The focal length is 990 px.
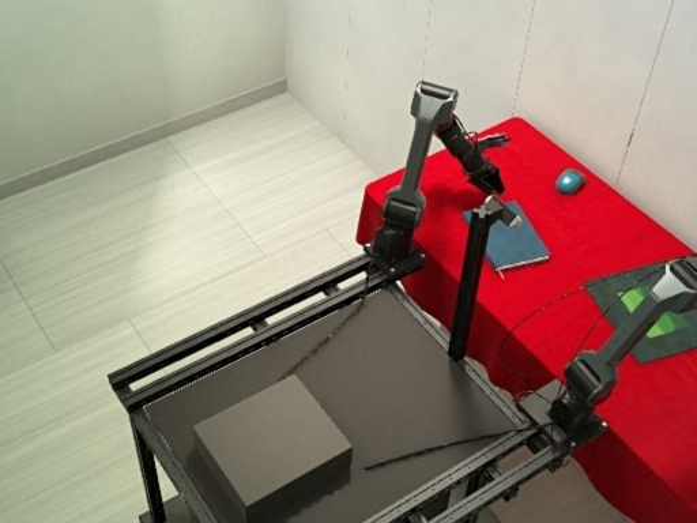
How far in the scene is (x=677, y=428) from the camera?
7.293 ft

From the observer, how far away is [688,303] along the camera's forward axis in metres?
1.97

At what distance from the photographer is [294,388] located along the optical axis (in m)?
2.17

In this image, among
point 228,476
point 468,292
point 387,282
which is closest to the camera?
point 228,476

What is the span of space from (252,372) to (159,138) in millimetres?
1945

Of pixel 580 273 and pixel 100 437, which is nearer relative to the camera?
pixel 580 273

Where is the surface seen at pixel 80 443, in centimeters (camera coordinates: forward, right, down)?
(301.3, -81.1, 55.1)

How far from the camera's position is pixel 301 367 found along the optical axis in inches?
90.58

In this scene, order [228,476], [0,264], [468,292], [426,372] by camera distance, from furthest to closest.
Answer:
[0,264], [426,372], [468,292], [228,476]

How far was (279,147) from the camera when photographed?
13.111ft

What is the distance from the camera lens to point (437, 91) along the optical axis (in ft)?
7.67

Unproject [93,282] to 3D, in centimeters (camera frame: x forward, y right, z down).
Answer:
(346.3, -88.9, 7.4)

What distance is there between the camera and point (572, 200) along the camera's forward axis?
2729mm

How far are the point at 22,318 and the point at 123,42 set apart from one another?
3.482 feet

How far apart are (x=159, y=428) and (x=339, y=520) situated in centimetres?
44.9

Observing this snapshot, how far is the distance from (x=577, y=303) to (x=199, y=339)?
0.93 m

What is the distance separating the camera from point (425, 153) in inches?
92.29

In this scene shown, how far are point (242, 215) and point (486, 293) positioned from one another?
1462mm

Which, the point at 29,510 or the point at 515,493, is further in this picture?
the point at 29,510

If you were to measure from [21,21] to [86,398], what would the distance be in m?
1.28

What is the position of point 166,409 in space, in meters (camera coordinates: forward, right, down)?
(2.207, -0.404, 0.328)

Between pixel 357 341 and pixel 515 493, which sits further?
pixel 357 341

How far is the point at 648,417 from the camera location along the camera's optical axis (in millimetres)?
2241
